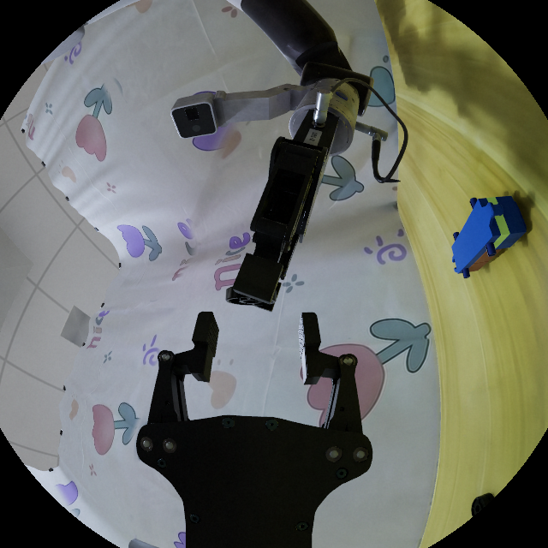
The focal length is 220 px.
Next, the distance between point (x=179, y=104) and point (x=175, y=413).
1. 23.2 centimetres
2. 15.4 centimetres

1

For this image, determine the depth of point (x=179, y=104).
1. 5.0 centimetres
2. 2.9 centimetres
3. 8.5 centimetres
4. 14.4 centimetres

4

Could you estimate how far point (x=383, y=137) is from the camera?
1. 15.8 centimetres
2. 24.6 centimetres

1

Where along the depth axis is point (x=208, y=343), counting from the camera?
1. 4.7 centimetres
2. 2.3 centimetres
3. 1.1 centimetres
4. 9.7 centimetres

4

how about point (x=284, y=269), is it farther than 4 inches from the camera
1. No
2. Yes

2

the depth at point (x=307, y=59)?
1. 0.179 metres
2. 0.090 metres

1

